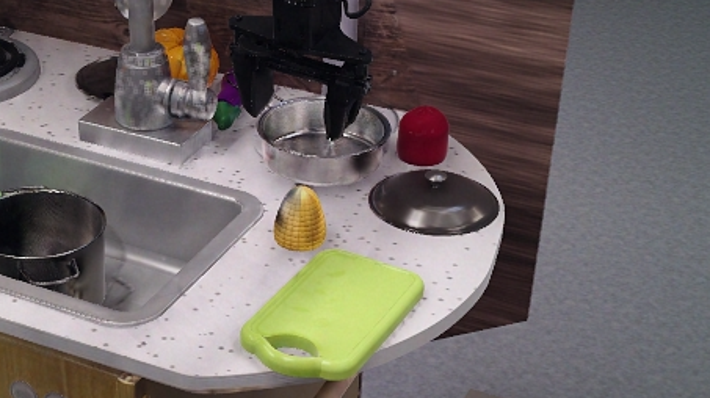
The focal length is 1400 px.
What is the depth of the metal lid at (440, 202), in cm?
100.2
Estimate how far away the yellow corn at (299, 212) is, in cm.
96.9
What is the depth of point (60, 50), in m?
1.242
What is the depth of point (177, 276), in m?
0.921
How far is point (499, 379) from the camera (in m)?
1.746
